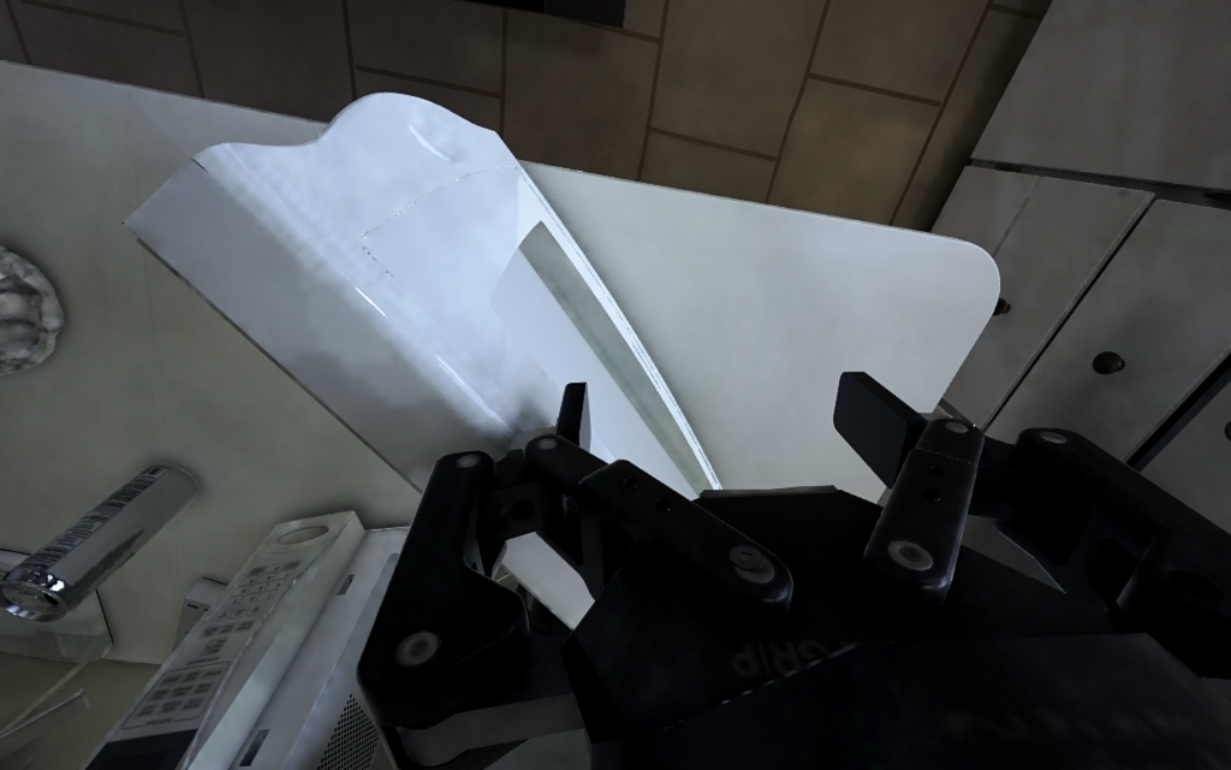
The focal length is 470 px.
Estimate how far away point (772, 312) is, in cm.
44.5
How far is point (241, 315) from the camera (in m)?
0.118
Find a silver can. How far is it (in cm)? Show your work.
Pixel: (136, 515)
Endpoints: (79, 518), (117, 569)
Apparent size = √((117 − 79)² + (569 − 518)²) = 64 px
Actual size ≈ 6.0 cm
Distance from the camera = focal length × actual size ÷ apparent size = 470 × 6.0 ÷ 64 = 44.1 cm
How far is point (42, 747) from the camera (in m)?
0.630
